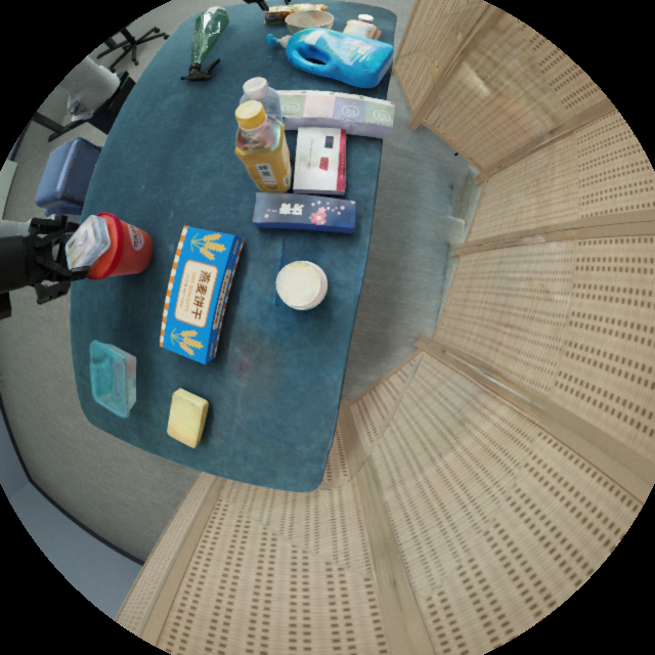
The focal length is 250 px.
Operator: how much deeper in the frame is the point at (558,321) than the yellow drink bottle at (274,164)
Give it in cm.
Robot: About 15.4 centimeters.
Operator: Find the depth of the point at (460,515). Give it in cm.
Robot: About 35.0 centimeters.
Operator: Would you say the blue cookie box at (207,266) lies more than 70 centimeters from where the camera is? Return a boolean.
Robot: False
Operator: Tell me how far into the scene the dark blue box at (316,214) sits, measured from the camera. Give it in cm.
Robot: About 35.6 centimeters.
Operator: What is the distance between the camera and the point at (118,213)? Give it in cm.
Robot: About 37.0 centimeters.
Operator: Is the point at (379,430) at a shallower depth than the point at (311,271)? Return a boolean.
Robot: False
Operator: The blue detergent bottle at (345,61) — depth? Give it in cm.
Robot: About 28.4 centimeters.
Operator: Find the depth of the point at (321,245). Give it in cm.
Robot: About 39.8 centimeters.
